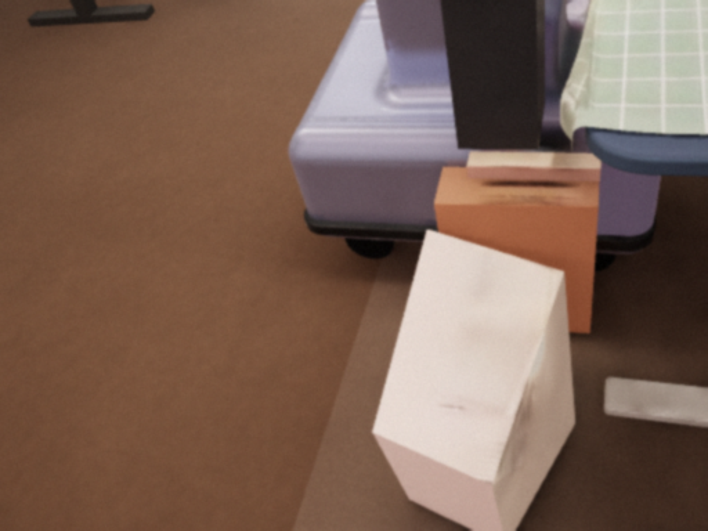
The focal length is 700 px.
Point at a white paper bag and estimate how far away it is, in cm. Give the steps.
Pixel: (466, 311)
Endpoints: (449, 518), (519, 257)
Apparent span = √((519 − 449)² + (518 − 257)²) = 270 px
Actual span ≈ 44.5 cm
Distance = focal length × actual span ÷ apparent span = 700 × 44.5 ÷ 270 = 115.4 cm
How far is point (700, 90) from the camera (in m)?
0.71
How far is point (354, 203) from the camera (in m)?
1.47
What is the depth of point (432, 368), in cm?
105.1
